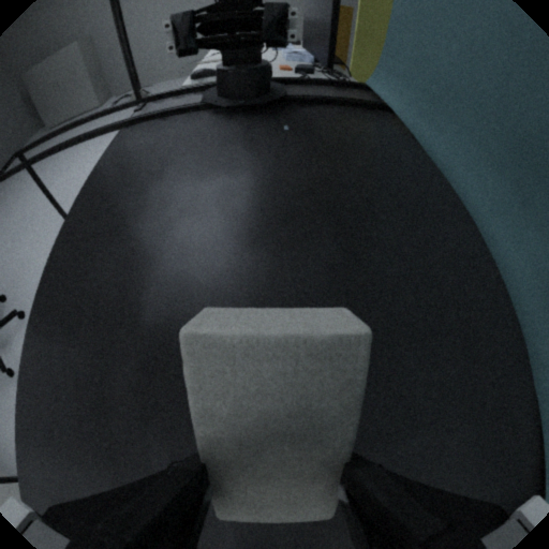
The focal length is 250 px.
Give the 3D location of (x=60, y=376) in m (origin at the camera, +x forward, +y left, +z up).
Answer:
(0.206, 0.258, -0.124)

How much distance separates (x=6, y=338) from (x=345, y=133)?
6.638 feet

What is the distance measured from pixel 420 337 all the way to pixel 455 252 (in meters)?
0.149

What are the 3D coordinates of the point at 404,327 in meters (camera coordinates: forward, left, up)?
(0.242, -0.141, -0.057)

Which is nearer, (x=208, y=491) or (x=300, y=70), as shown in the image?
(x=208, y=491)

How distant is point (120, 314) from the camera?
0.248m

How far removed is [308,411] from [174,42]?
1.146 ft

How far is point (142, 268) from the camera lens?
27.9 centimetres

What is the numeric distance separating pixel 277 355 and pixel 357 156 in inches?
16.65

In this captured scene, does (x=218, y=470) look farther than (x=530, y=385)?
No

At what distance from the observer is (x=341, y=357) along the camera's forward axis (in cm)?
6.8

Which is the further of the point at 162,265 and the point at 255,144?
the point at 255,144

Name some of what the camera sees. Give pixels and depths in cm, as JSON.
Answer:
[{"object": "white sponge", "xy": [286, 384], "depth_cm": 6.9}]

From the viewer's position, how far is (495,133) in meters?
0.241

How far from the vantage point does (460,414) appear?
0.619 feet

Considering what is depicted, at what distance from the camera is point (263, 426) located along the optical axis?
7.1cm

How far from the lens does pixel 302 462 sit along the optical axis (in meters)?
0.073

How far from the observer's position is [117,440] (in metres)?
0.181
